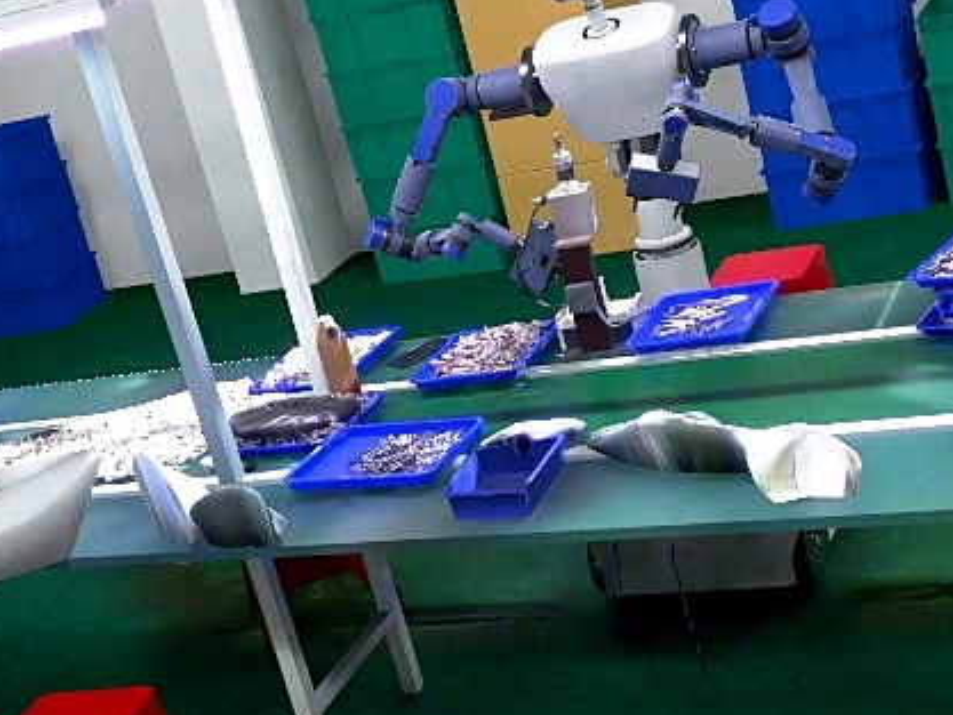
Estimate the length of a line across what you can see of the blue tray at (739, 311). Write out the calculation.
Physical size ≈ 26.9 cm
Opposite edges: (637, 327), (763, 309)
Size in the image = √((763 - 637)² + (327 - 309)²) = 127 px
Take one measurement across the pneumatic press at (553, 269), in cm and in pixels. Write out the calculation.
Physical size ≈ 17.4 cm
Opposite edges: (517, 274), (596, 265)
Size in the image = √((596 - 517)² + (274 - 265)²) = 80 px
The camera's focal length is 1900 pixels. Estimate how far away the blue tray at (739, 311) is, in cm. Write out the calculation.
Distance from the camera = focal length × physical size / size in the image = 1900 × 26.9 / 127 = 402.4 cm
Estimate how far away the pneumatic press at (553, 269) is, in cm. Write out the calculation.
Distance from the camera = focal length × physical size / size in the image = 1900 × 17.4 / 80 = 413.2 cm
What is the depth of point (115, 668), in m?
5.223
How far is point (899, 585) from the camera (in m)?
4.439
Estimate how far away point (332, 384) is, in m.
4.239
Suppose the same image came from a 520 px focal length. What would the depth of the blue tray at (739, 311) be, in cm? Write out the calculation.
Distance from the camera = focal length × physical size / size in the image = 520 × 26.9 / 127 = 110.1 cm
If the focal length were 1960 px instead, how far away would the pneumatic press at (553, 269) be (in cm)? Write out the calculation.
Distance from the camera = focal length × physical size / size in the image = 1960 × 17.4 / 80 = 426.3 cm
